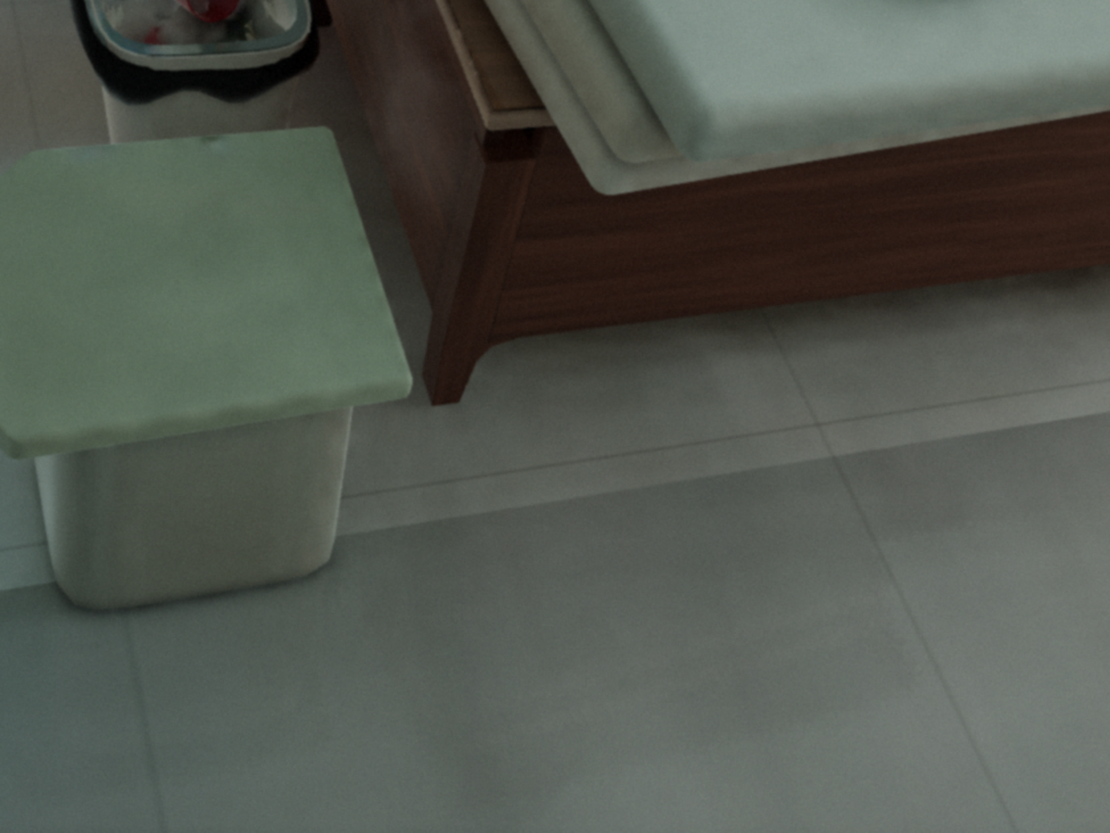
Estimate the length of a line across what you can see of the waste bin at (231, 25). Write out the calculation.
Actual size: about 24.7 cm
Edge pixels: (75, 25), (312, 5)
Size in the image = sqrt((312 - 75)^2 + (25 - 5)^2) = 238 px
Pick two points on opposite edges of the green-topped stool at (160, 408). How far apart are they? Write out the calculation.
Actual size: about 44.7 cm
Edge pixels: (76, 147), (220, 591)
Size in the image = sqrt((220 - 76)^2 + (591 - 147)^2) = 467 px
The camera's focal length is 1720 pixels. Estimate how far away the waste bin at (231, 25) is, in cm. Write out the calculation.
Distance from the camera = focal length * actual size / size in the image = 1720 * 24.7 / 238 = 178.5 cm
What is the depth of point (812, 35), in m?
1.400
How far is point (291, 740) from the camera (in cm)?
160.6
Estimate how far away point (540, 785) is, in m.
1.626
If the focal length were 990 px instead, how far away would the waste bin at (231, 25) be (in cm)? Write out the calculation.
Distance from the camera = focal length * actual size / size in the image = 990 * 24.7 / 238 = 102.7 cm
